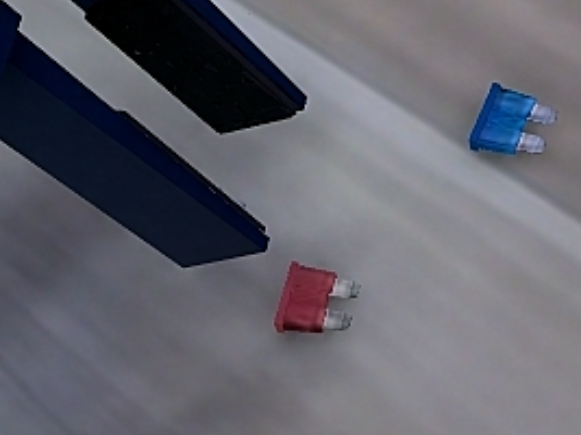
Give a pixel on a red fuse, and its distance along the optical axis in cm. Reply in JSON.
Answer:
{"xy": [305, 294], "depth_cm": 50.1}

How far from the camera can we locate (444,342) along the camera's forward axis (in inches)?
19.12

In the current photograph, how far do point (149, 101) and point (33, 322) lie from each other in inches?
2.96

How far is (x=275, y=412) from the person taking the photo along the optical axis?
489 mm

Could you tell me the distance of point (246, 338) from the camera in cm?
50.4

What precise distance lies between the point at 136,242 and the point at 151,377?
0.143ft

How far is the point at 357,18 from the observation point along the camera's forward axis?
55.0 centimetres

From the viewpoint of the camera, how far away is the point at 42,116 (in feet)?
1.34

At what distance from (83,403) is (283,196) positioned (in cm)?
7.8

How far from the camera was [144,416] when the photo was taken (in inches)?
19.68

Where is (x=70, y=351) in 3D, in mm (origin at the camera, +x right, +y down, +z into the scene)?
(-59, 36, 518)

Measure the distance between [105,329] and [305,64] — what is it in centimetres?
9.5

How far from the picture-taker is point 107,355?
0.51 metres

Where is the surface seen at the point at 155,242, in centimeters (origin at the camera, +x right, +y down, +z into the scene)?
(-3.1, 0.6, 45.1)

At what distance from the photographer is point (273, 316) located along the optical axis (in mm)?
505

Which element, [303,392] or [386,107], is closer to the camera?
[303,392]
